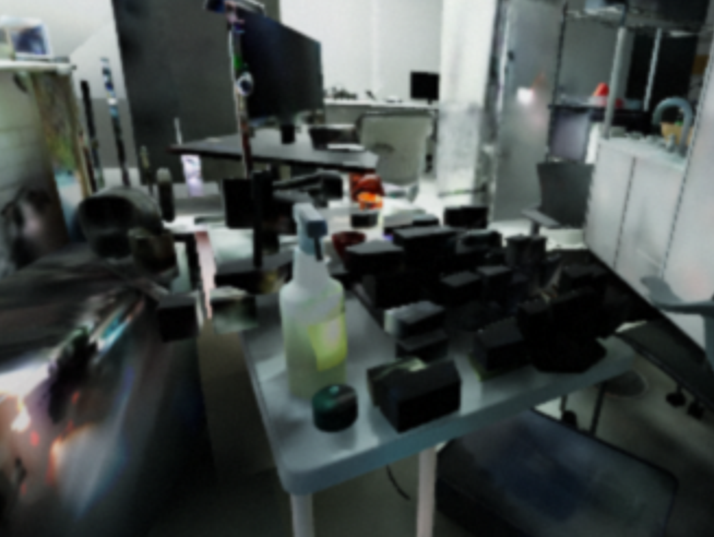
From the viewpoint of this photo, the flat box at (590, 516) is 97 centimetres away.
The camera sees the spray bottle at (313, 356) at a depth of 68 centimetres.
Depth-wise, of pixel (614, 404) and pixel (553, 483), the nearer is pixel (553, 483).
